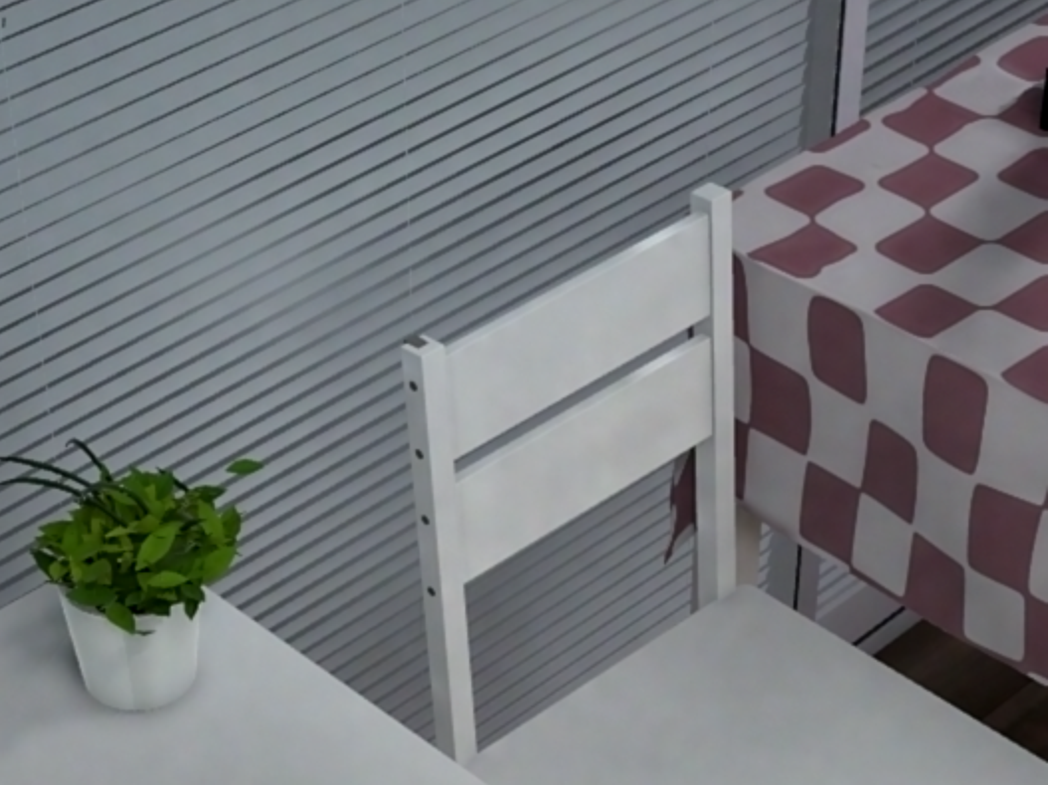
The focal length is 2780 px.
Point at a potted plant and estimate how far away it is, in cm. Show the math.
Pixel: (132, 567)
Opposite edges: (57, 590), (234, 508)
Span in pixels = √((234 - 57)² + (590 - 508)²) = 195 px
Physical span ≈ 14.0 cm
Distance = focal length × physical span / span in pixels = 2780 × 14.0 / 195 = 199.6 cm
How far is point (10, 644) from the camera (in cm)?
210.6
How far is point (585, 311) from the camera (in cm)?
236.0
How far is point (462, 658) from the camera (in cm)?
242.3
